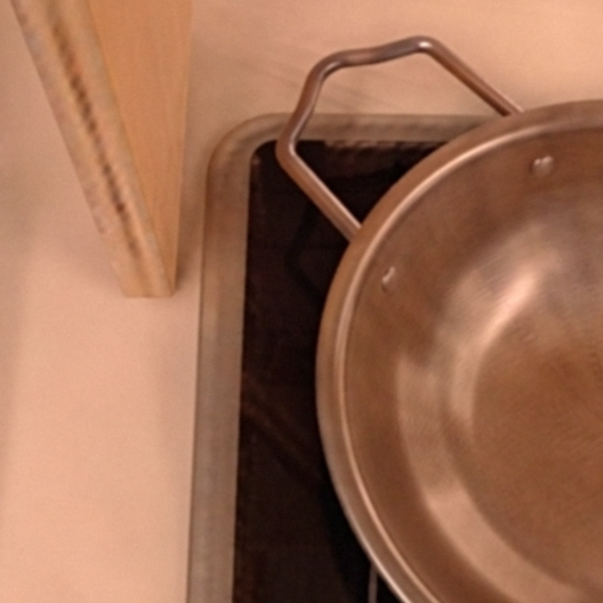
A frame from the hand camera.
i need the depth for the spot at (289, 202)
243mm.
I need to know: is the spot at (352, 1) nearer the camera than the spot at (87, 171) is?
Nope.
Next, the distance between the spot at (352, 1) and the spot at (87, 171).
91mm.
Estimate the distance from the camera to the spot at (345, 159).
246mm.
